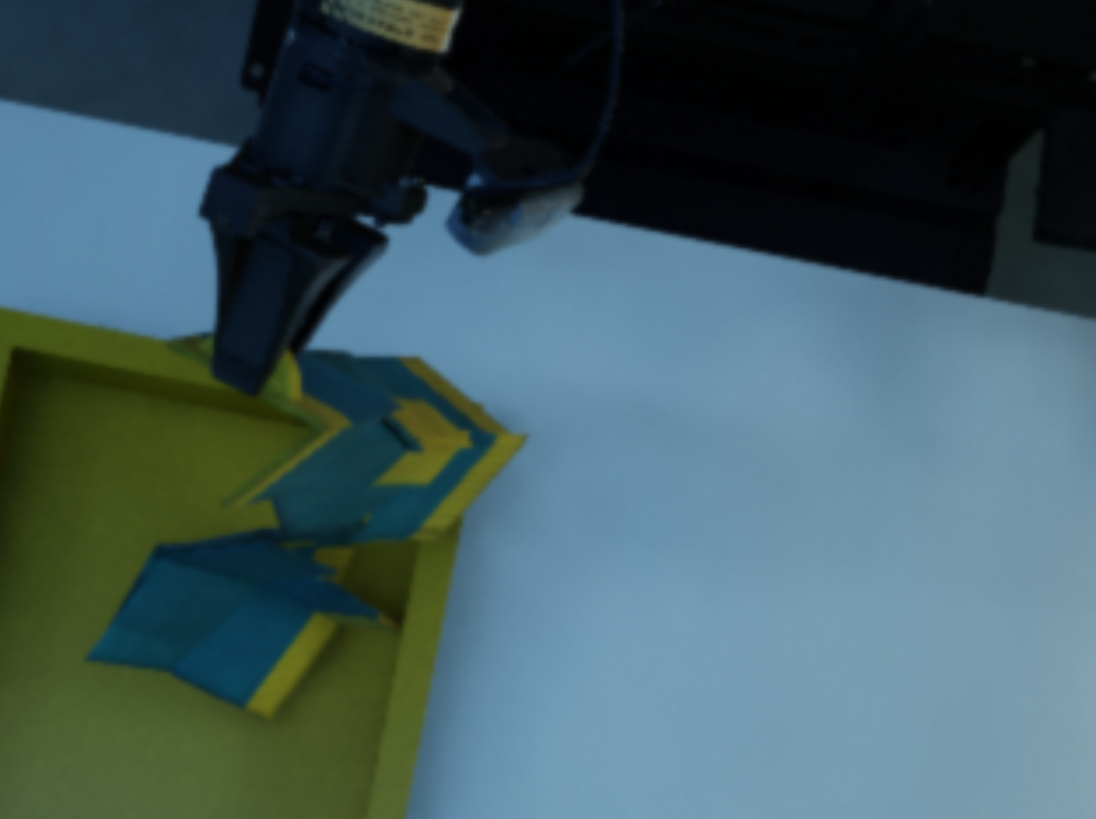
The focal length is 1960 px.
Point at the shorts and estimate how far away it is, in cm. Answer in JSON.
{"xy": [376, 435], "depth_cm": 87.5}
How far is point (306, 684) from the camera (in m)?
1.184
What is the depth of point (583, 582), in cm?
121.0
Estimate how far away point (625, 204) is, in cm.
183.4
